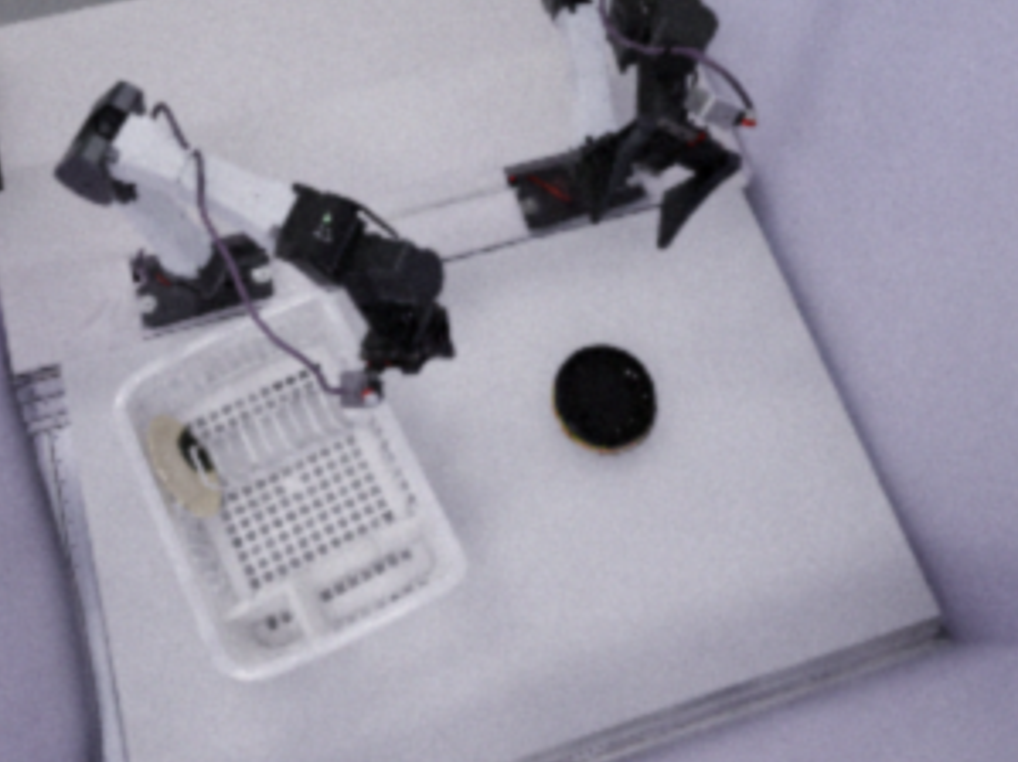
Query: Determine whether the black plate at (617, 396) is narrower than 300 millimeters.
1: No 2: Yes
Result: 2: Yes
Query: I'm wondering how far the beige plate at (161, 430) is from the white dish rack at (253, 644).
1: 307 millimeters 2: 87 millimeters 3: 164 millimeters 4: 576 millimeters
Result: 1: 307 millimeters
Query: At what distance from the camera does the beige plate at (161, 430) appear?
1: 740 millimeters 2: 1045 millimeters
Result: 2: 1045 millimeters
Query: Would you mind estimating how wide the white dish rack at (253, 644) is?
1: 318 millimeters 2: 155 millimeters
Result: 1: 318 millimeters
